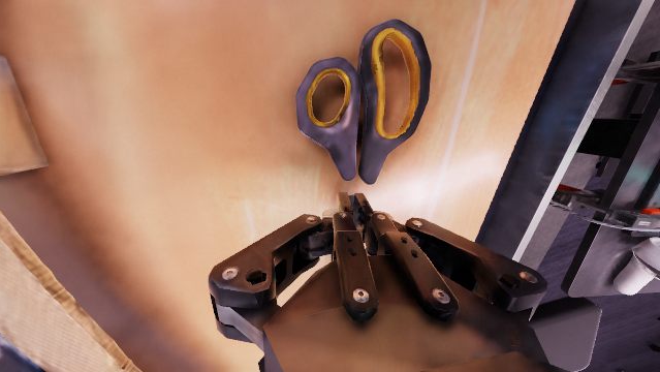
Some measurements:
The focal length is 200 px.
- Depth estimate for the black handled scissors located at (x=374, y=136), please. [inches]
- 5.4 inches.
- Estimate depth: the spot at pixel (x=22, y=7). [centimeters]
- 11.9 centimeters.
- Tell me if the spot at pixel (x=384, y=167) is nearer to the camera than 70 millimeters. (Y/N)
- N.
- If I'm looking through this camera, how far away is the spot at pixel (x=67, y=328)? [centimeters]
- 12.9 centimeters.
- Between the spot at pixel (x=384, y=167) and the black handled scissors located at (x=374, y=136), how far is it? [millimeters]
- 39 millimeters.
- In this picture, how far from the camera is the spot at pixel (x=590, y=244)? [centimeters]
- 38.1 centimeters.
